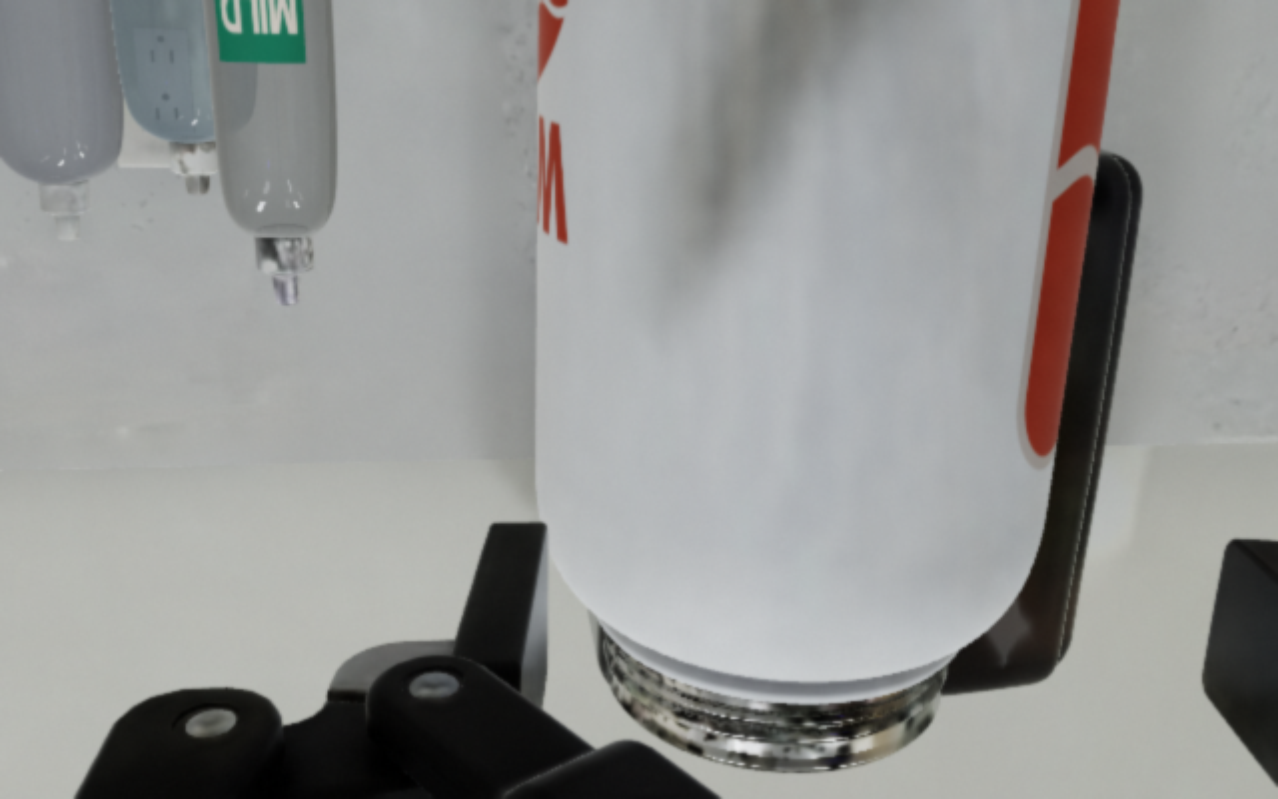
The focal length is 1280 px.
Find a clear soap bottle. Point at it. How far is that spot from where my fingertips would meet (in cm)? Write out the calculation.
Where the fingertips would meet: at (863, 557), depth ≈ 17.3 cm
Clear soap bottle: at (262, 46), depth ≈ 57.0 cm
Ahead = object depth - fingertip depth = 57.0 - 17.3 = 39.7 cm
Right of the fingertips ≈ -19.8 cm
Down from the fingertips ≈ -17.8 cm
Distance = √(ahead² + right² + down²) = √(39.7² + (-19.8)² + (-17.8)²) = 47.8 cm
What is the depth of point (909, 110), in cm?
16.6
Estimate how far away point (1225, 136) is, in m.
0.97
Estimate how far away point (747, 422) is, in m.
0.18
